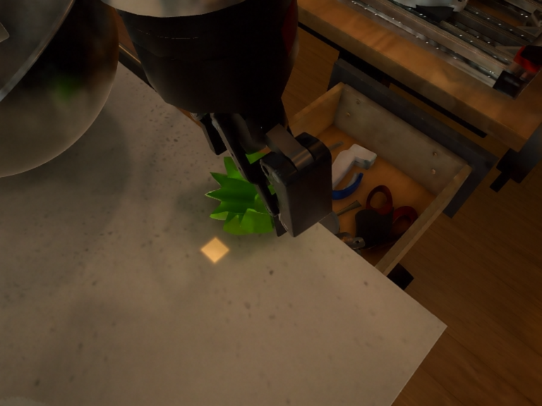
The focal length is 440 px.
Based on this photo, what's the distance between the scissors at x=372, y=228 and point x=334, y=302? approximately 39.9 centimeters
Based on this photo, what's the distance between point x=459, y=269 and point x=169, y=227? approximately 126.1 centimeters
Based on this photo, what's the distance between point x=536, y=285 and point x=10, y=392? approximately 149.3 centimeters
Based on this photo, what's the distance between point x=519, y=394 and point x=61, y=140? approximately 132.2 centimeters
If I'm looking through this camera, how far away is the scissors at x=372, y=228? approximately 68.6 centimeters
Looking at this photo, what's the depth of point x=169, y=227? approximately 32.6 centimeters
Of the two, point x=334, y=302 and point x=459, y=269, which one is farther back? point x=459, y=269
How far away from the viewer does point x=519, y=394 sit? approximately 118.0 centimeters
